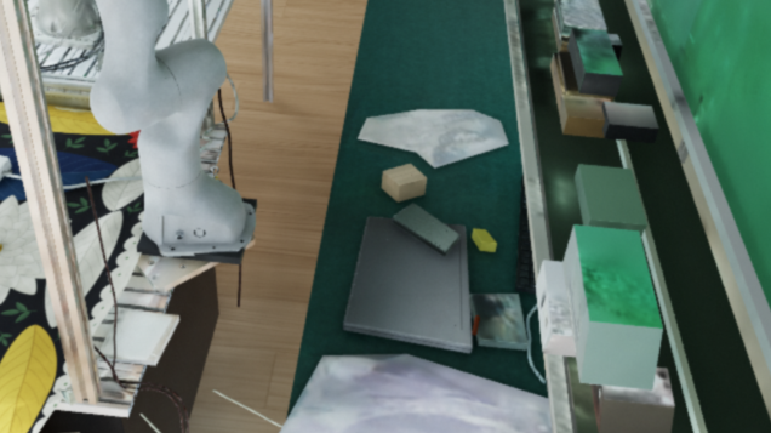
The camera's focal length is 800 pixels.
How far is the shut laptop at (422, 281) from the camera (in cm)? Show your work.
Actual span ≈ 22.2 cm
Edge pixels: (355, 268), (469, 290)
Span in the image = √((469 - 355)² + (290 - 268)²) = 116 px
Distance = focal length × actual span / span in the image = 800 × 22.2 / 116 = 153.1 cm
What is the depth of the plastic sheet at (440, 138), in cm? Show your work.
Actual span ≈ 36.0 cm
Edge pixels: (357, 137), (507, 140)
Span in the image = √((507 - 357)² + (140 - 137)²) = 150 px
Distance = focal length × actual span / span in the image = 800 × 36.0 / 150 = 192.0 cm
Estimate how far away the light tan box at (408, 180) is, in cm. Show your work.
Actual span ≈ 10.1 cm
Edge pixels: (381, 189), (425, 176)
Span in the image = √((425 - 381)² + (189 - 176)²) = 46 px
Distance = focal length × actual span / span in the image = 800 × 10.1 / 46 = 175.7 cm
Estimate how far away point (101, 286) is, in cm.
150.0
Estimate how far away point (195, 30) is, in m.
1.73
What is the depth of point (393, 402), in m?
1.31
